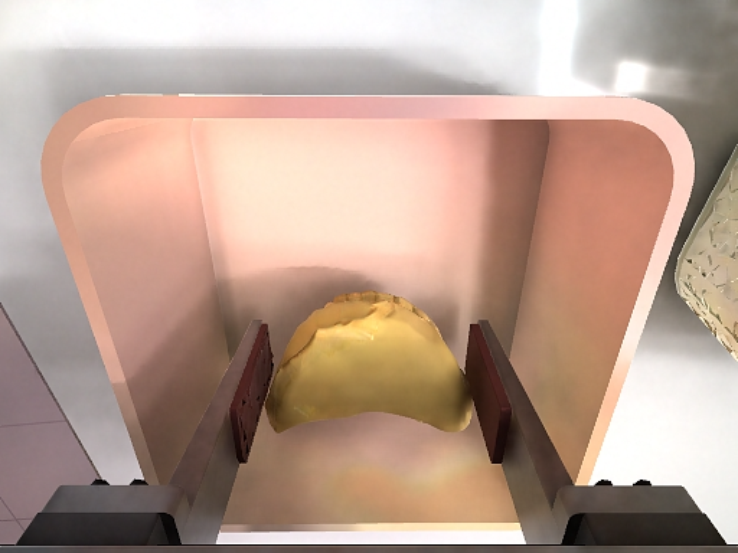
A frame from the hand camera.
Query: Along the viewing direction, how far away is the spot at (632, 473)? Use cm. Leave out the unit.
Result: 22.8
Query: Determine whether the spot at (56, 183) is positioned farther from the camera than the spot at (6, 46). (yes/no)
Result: no
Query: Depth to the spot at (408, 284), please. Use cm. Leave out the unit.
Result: 17.4
